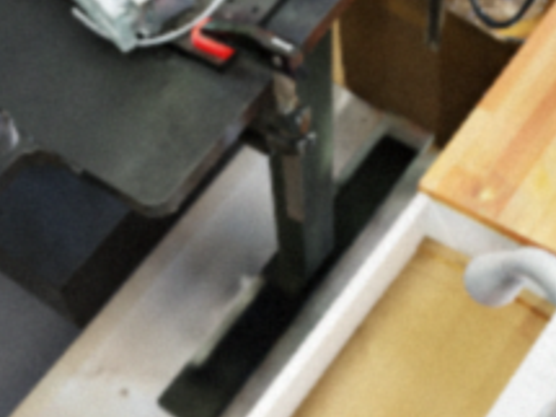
Prompt: does the surface at (x=58, y=379) exceed 2 m in distance from the camera
Response: no

Prompt: Please verify whether the lens is less than 0.99 m from the gray faucet located at (x=497, y=270).
Response: yes

Prompt: Which of the surface at (x=182, y=247) and the surface at (x=438, y=335) is at the front, depth-wise?
Response: surface at (x=438, y=335)

Prompt: Straight-line distance, the gray faucet located at (x=497, y=270) to the surface at (x=166, y=107) (metres)? Leave out the unit.
Response: 0.31

Prompt: What's the camera depth reading for the surface at (x=329, y=42) (metres)? Leave out the unit.
Response: 1.04

